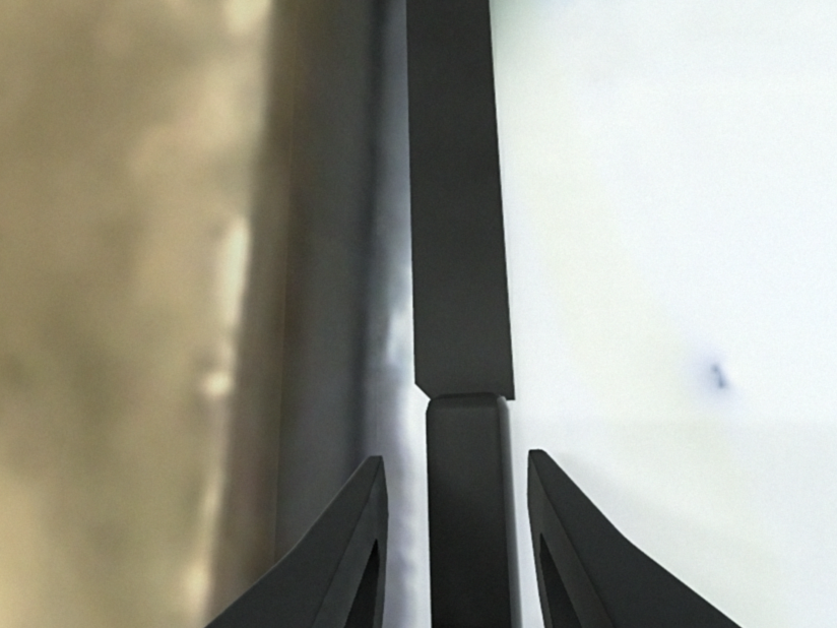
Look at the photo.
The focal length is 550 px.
[INFO] the black knife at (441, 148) forward offset from the gripper tips along the gripper's pointing direction: 0.063 m
[INFO] sideways and up-down fingertip shift to the black knife: 0.003 m left / 0.051 m up
[INFO] TCP correction for the surface at (261, 249): 0.038 m left / 0.041 m up
[INFO] side offset from the jaws to the surface at (294, 356): 0.031 m left
[INFO] the surface at (294, 356) approach depth from fingertips: 0.007 m
